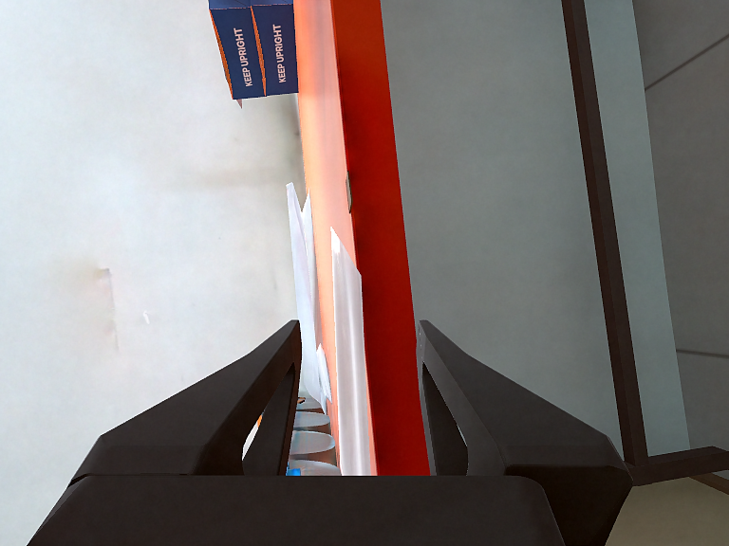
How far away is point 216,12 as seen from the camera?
1.954 ft

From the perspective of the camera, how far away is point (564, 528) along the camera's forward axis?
0.233 ft

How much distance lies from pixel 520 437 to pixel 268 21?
698 millimetres

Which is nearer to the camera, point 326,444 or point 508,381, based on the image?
point 508,381

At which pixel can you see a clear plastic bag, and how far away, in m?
[347, 399], 0.204 m

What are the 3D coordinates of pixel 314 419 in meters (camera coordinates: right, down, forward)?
(-0.076, 0.222, 0.647)

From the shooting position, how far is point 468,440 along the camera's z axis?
0.270 feet

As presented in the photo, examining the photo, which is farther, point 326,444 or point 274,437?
point 326,444

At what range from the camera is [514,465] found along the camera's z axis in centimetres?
6.3

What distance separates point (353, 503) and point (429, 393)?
0.232 ft

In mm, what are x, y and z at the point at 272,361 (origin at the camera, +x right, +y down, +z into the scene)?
(-22, 22, 103)

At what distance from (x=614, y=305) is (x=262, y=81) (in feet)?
2.595

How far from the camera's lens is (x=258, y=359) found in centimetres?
10.2

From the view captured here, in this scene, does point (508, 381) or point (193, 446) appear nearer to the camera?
point (193, 446)

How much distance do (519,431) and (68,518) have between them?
0.219 feet

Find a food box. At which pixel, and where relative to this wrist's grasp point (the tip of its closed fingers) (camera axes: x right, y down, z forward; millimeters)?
(236, 57), offset (-198, -358, 523)

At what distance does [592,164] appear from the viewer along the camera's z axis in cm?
87.6

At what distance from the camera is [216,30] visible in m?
0.621

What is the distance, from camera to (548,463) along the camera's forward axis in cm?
6.3
